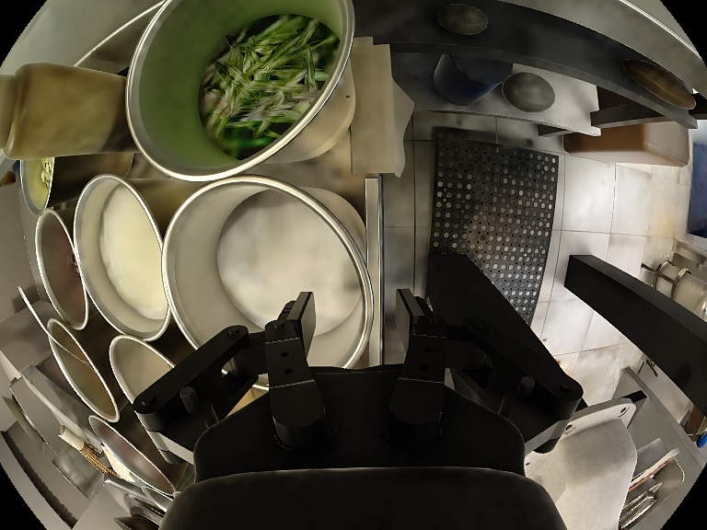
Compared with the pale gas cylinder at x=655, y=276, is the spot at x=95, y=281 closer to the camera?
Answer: Yep.
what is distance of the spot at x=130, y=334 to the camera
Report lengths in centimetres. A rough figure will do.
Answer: 16 cm from the camera.
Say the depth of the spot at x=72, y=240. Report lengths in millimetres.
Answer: About 144 mm.
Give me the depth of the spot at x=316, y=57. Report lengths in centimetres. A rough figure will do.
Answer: Looks like 13 cm.
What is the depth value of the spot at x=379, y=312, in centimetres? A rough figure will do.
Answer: Maybe 19 cm.
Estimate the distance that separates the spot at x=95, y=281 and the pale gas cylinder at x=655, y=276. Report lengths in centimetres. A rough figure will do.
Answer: It comes to 178 cm.
